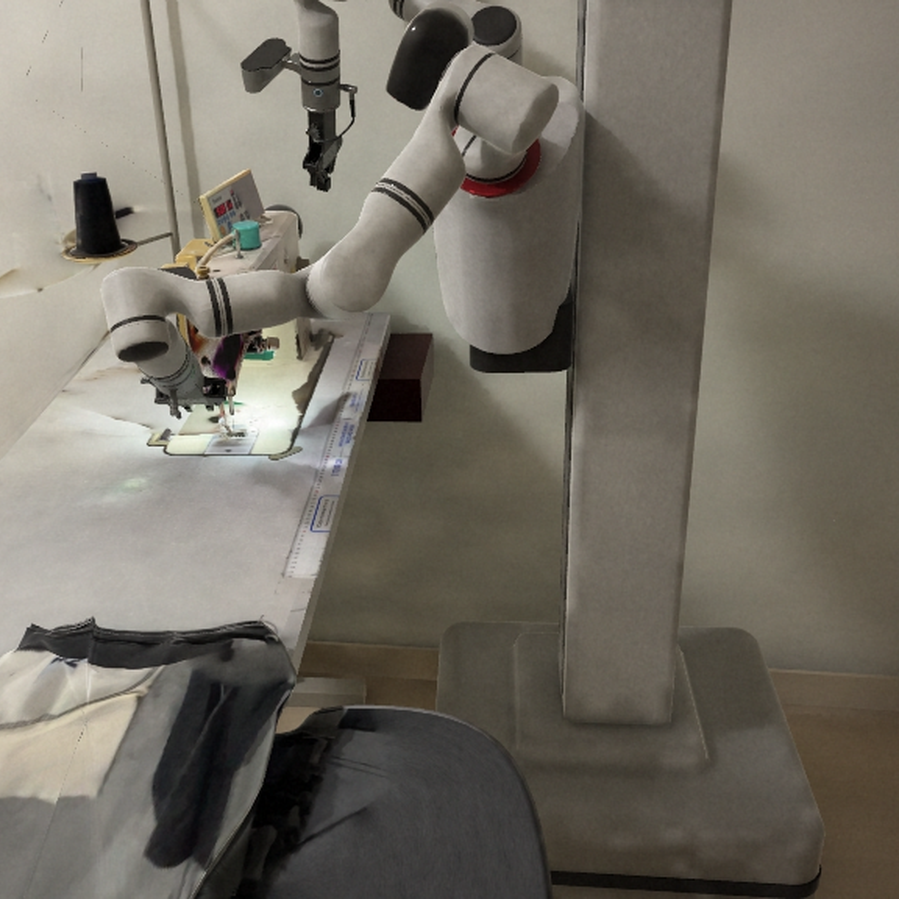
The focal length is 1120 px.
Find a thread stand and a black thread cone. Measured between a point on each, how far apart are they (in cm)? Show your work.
Thread stand: at (161, 120), depth: about 189.2 cm
Black thread cone: at (89, 202), depth: about 180.8 cm
Difference in the image plane: about 18.8 cm
Depth difference = 189.2 - 180.8 = 8.4 cm
Straight-line distance = sqrt(difference in the image plane^2 + depth difference^2) = sqrt(18.8^2 + 8.4^2) = 20.6 cm
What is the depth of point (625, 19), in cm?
124.1
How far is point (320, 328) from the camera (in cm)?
195.8
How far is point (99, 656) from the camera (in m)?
1.047
